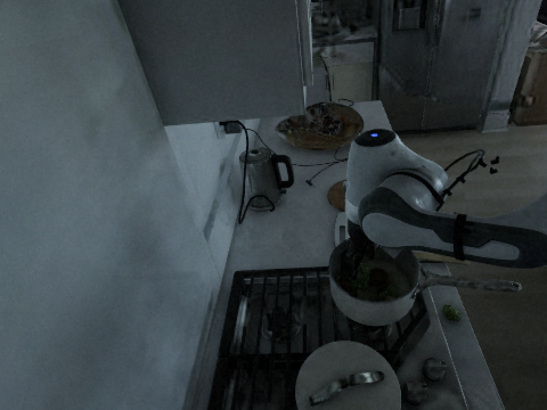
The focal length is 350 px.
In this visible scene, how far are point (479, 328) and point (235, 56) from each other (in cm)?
182.1

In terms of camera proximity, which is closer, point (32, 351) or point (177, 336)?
point (32, 351)

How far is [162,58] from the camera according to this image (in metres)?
0.620

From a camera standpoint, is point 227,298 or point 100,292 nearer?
point 100,292

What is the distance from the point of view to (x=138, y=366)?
0.564 meters

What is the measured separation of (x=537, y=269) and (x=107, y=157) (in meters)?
2.318

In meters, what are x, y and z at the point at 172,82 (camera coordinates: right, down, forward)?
(-0.181, -0.221, 0.645)

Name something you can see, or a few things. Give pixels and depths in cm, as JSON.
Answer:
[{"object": "brown basket", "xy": [295, 133], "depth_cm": 145.3}, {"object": "open white pot", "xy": [350, 310], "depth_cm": 75.1}, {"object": "hob grate", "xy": [236, 285], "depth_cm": 93.0}, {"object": "steel kettle", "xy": [270, 180], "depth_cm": 116.8}]

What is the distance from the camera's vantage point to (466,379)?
2.313 feet

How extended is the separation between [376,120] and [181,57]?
1212 millimetres

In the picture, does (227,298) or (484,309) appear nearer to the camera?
(227,298)

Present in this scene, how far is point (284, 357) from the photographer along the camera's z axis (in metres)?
0.782

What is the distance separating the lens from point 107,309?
1.633 ft

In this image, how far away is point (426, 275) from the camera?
74.0cm

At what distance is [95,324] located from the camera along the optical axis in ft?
1.544

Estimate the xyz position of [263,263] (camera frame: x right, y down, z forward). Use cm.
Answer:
(-2.7, 17.3, 103.6)

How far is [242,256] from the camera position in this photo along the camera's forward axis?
107.1cm

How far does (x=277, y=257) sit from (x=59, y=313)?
0.683 meters
